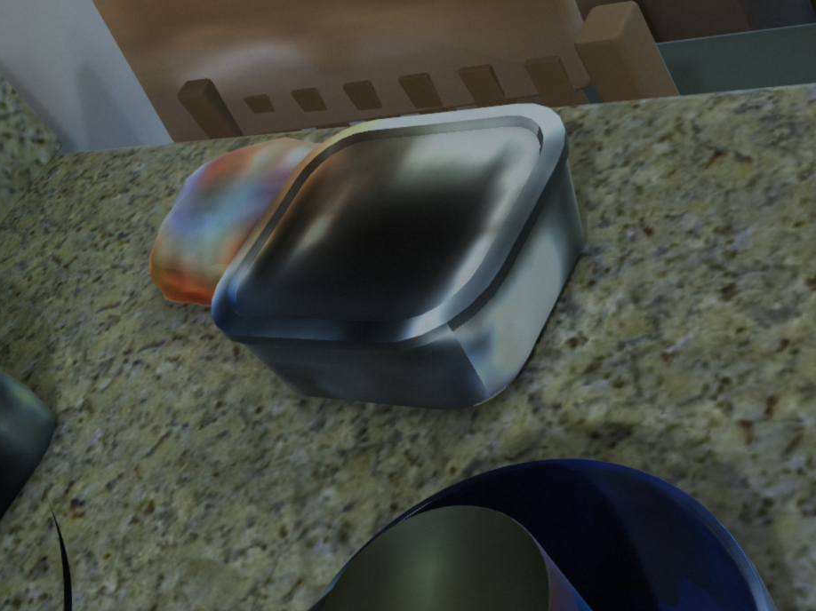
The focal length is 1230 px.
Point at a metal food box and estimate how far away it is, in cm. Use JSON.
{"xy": [400, 307], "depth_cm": 52.1}
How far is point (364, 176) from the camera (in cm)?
60.6
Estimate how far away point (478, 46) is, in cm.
79.2
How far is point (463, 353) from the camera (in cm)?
51.4
